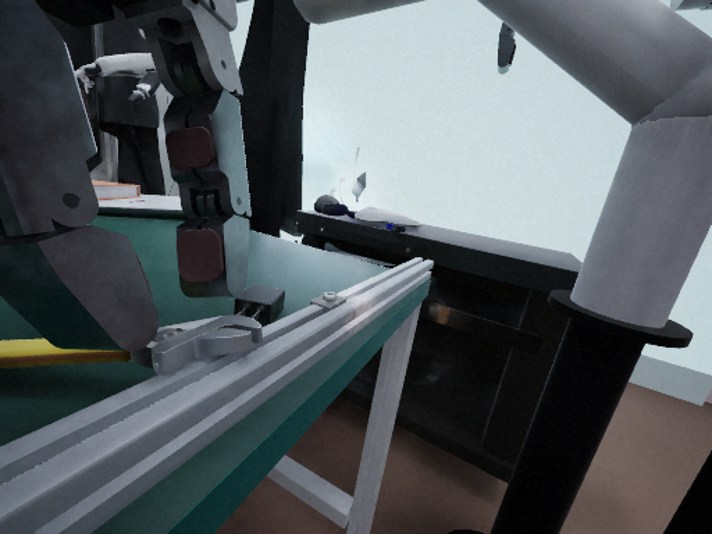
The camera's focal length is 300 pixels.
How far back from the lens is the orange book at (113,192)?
Approximately 67.1 cm.
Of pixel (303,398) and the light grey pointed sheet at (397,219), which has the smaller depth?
It looks like pixel (303,398) is nearer.
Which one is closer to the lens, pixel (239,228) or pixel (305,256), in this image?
Pixel (239,228) is closest.
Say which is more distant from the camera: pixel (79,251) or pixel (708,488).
Pixel (708,488) lies farther out.
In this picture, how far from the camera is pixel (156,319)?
It's roughly 13.0 cm from the lens.
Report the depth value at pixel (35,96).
Maybe 9.0 cm.
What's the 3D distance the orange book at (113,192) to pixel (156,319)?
Roughly 73.5 cm.
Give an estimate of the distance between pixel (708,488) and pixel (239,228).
Roughly 33.5 cm in a straight line.
